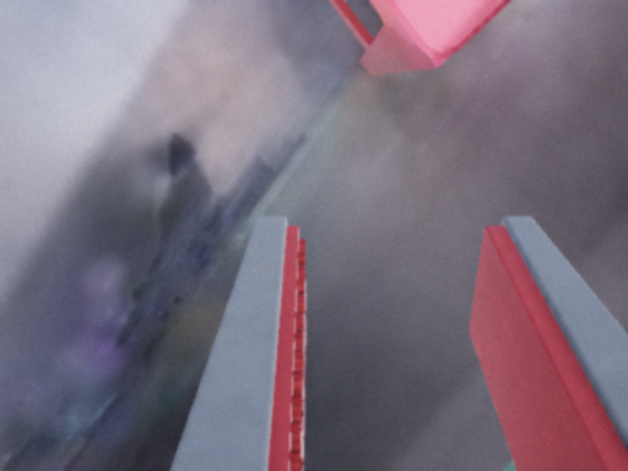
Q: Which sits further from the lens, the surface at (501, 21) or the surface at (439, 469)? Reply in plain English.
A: Of the pair the surface at (439, 469) and the surface at (501, 21), the one farther out is the surface at (439, 469).
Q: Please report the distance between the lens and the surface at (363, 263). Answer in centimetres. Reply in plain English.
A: The depth of the surface at (363, 263) is 106.1 centimeters.
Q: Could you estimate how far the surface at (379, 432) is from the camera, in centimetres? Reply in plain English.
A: Along the camera's viewing axis, the surface at (379, 432) is 118.9 centimeters out.
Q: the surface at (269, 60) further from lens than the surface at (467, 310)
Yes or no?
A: No.
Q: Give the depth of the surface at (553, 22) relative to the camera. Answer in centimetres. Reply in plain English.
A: The camera sees the surface at (553, 22) at a depth of 92.9 centimeters.
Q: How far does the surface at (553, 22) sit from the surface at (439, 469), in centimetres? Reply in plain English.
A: The surface at (439, 469) and the surface at (553, 22) sit about 81.9 centimeters from each other.
